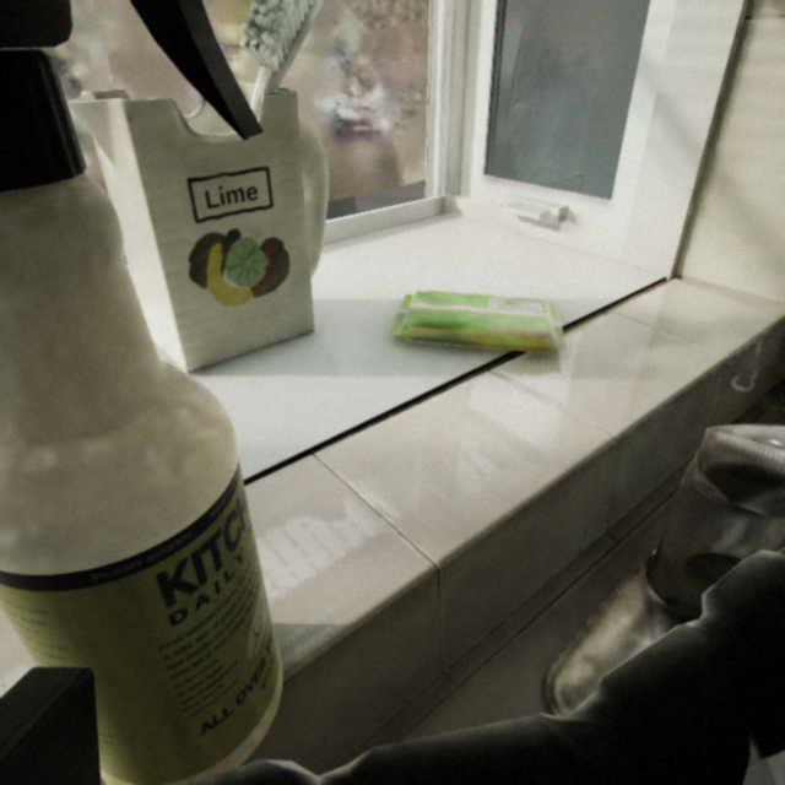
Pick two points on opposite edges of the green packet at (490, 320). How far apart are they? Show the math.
True span ~ 13.3 cm
Edge pixels: (397, 313), (561, 327)
Apparent span = sqrt((561 - 397)**2 + (327 - 313)**2) = 165 px
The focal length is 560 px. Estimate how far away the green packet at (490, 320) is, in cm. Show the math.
Distance = focal length * true span / apparent span = 560 * 13.3 / 165 = 45.1 cm
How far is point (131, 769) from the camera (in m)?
0.17
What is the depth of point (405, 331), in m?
0.44
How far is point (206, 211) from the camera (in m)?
0.36
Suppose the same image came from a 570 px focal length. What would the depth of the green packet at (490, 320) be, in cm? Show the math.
Distance = focal length * true span / apparent span = 570 * 13.3 / 165 = 45.9 cm
